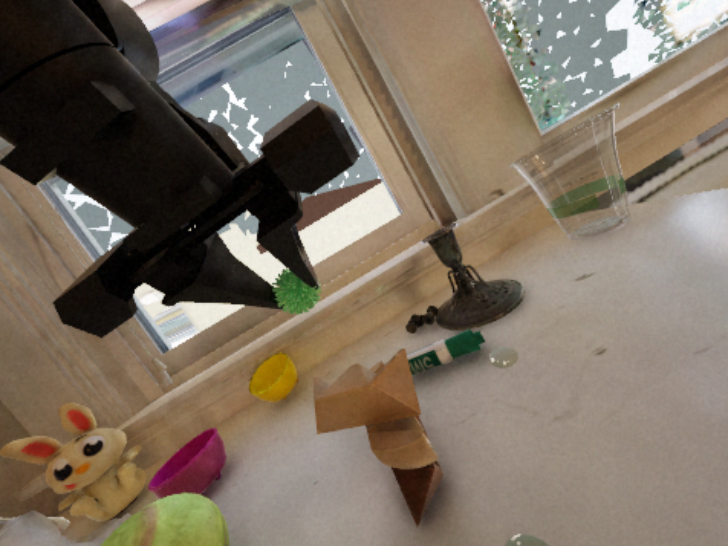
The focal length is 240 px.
From where this photo was taken, how far away is the angular brown sculpture at [341, 412] in cm? A rough figure will do.
Maybe 12 cm.
How far is the green spiky ball at [291, 286] from me, looking through this camera in cm? A rough figure will do.
The depth is 18 cm.
the point at [693, 71] or the magenta cup at [204, 453] nearer to camera
Looks like the magenta cup at [204, 453].
